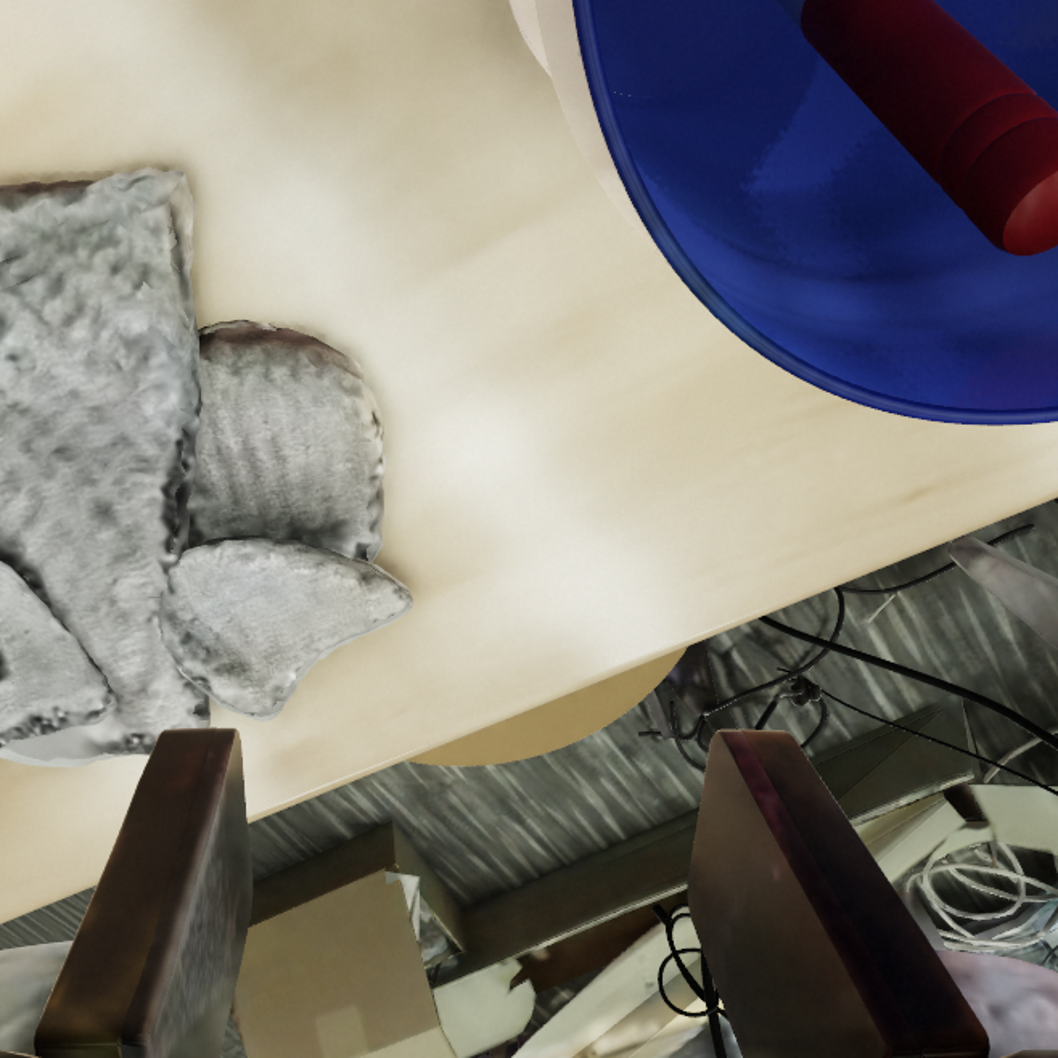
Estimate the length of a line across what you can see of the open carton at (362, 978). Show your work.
Real span ≈ 37.5 cm
Opposite edges: (236, 1029), (464, 938)
Span in the image = sqrt((464 - 236)^2 + (1029 - 938)^2) = 245 px
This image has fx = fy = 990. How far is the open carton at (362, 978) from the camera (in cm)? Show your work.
Distance = focal length * real span / span in the image = 990 * 37.5 / 245 = 151.5 cm
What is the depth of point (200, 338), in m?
0.23
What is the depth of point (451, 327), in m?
0.23
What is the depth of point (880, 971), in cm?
6.4
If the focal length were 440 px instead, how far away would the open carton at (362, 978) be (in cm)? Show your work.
Distance = focal length * real span / span in the image = 440 * 37.5 / 245 = 67.3 cm
